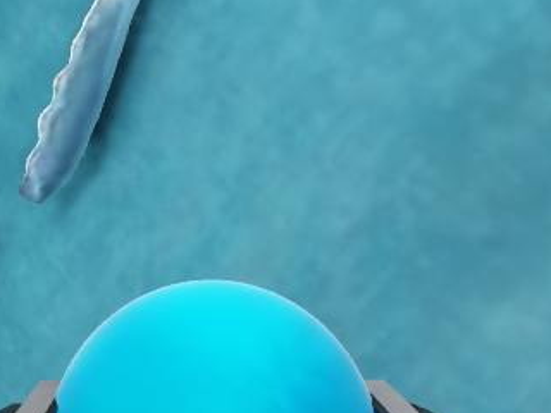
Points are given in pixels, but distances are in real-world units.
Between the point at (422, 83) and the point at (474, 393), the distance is 9.2 cm.
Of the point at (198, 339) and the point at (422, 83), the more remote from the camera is the point at (422, 83).
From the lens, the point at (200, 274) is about 22.4 cm away.
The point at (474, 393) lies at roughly 20.2 cm from the camera.
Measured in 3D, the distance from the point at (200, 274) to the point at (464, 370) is 8.7 cm.
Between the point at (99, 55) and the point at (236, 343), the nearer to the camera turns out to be the point at (236, 343).
